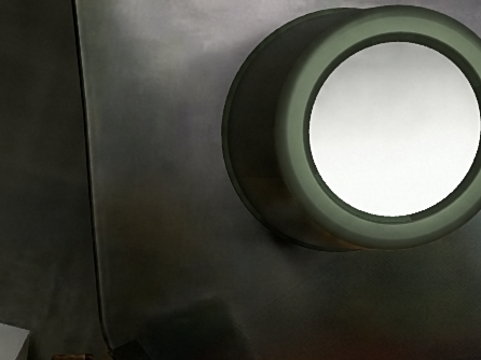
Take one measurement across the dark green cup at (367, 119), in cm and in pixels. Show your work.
Physical size: about 5.2 cm
Opposite edges: (361, 8), (374, 249)
Size in the image = sqrt((374 - 361)^2 + (249 - 8)^2) = 241 px
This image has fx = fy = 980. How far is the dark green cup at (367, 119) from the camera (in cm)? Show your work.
Depth = focal length * physical size / size in the image = 980 * 5.2 / 241 = 21.1 cm
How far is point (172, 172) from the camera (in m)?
0.277
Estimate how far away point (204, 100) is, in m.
0.274
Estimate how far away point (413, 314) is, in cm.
28.5
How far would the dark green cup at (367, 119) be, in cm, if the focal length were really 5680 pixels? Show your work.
Depth = focal length * physical size / size in the image = 5680 * 5.2 / 241 = 122.6 cm
